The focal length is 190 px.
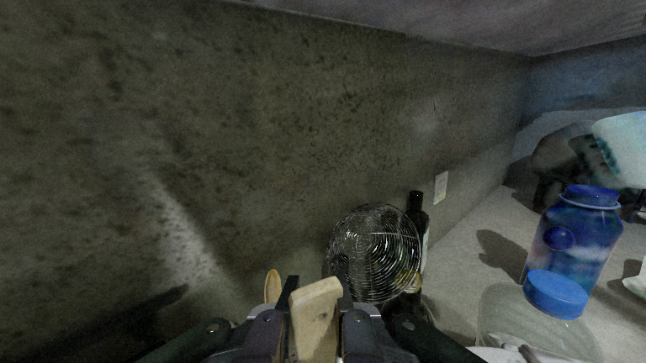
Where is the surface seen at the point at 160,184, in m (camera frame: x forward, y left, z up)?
(0.187, 0.163, -0.003)

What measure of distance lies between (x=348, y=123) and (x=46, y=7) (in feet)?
0.97

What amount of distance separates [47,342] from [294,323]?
257 mm

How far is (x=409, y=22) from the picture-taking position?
29.6 cm

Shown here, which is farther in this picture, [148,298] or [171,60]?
[148,298]

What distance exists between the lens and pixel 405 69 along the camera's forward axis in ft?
1.18

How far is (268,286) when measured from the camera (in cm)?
25.1

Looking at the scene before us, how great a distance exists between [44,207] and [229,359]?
211 millimetres

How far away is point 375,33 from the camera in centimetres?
29.9

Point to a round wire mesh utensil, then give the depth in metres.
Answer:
(331, 247), 0.282 metres

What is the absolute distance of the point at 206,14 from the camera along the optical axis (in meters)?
0.18

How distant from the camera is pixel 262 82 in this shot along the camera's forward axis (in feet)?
0.72

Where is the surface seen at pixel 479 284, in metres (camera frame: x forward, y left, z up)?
(0.489, -0.411, -0.270)

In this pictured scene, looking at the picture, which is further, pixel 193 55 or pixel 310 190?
pixel 310 190

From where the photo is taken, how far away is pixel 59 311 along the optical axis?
0.17 metres

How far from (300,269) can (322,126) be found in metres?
0.24

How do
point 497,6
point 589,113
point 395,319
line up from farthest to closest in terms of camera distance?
point 589,113
point 497,6
point 395,319

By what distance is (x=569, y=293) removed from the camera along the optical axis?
182mm
